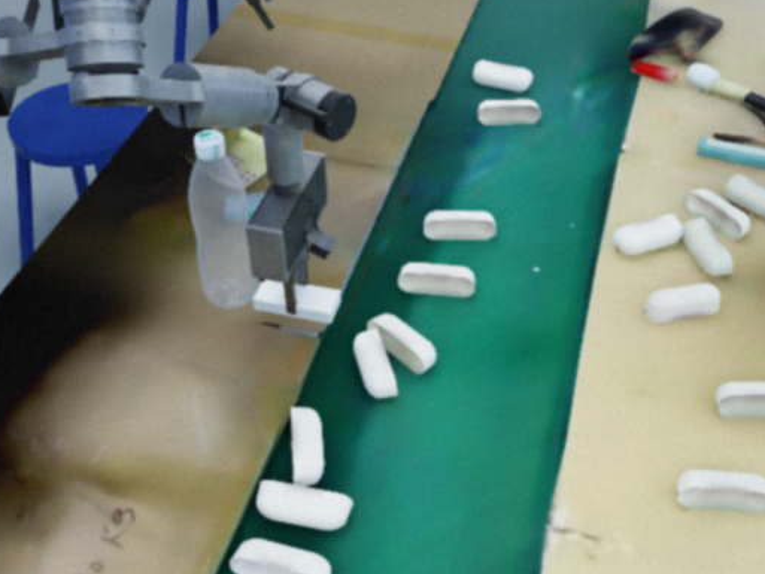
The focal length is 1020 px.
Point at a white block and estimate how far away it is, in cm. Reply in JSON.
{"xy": [267, 297], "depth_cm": 132.0}
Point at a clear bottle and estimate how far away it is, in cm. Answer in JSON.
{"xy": [221, 264], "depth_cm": 133.9}
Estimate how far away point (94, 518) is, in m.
1.15
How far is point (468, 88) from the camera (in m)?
1.88
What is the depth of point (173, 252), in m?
1.49
